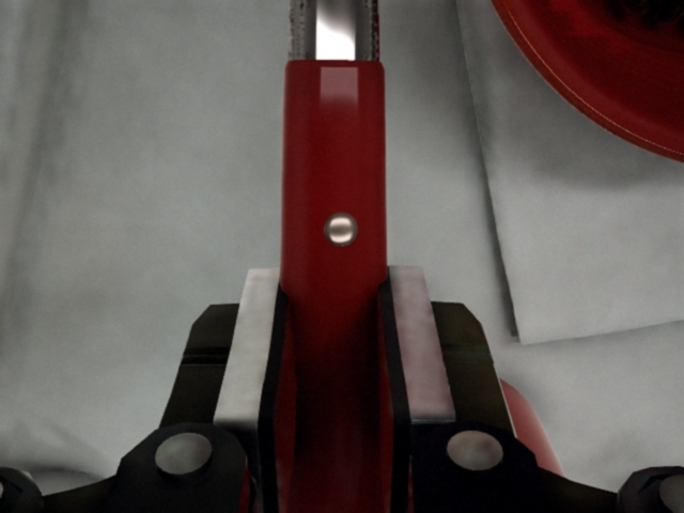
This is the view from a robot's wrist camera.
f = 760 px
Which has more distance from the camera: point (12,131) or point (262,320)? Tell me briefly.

Point (12,131) is the farther one.

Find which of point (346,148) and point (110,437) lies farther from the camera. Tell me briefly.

Point (110,437) is further.

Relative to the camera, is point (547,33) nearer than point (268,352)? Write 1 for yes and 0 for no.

0

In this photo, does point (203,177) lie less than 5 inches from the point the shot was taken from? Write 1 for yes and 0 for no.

0

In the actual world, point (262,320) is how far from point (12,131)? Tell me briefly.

It comes to 5.8 inches.

